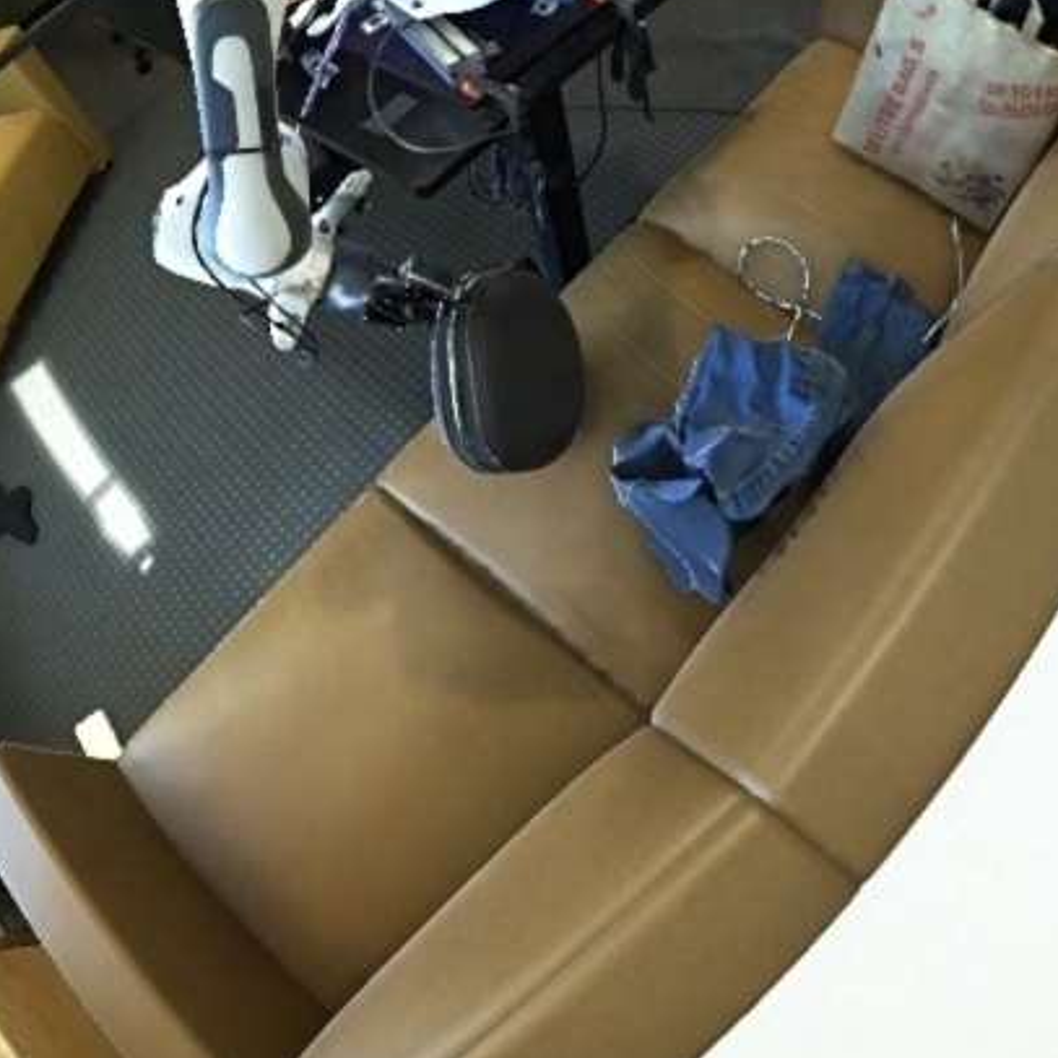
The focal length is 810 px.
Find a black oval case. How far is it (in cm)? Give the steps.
Location: (526, 404)
Edge pixels: (508, 262), (508, 473)
Size in pixels = 473 - 262 = 211 px
Actual size ≈ 24.3 cm
Distance = focal length × actual size / size in pixels = 810 × 24.3 / 211 = 93.3 cm
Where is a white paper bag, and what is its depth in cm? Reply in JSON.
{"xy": [937, 128], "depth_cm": 97.0}
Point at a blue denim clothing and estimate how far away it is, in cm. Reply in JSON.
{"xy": [781, 391], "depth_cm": 88.6}
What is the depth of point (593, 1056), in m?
0.466
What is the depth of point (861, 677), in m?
0.534
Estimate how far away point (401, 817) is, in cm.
93.1
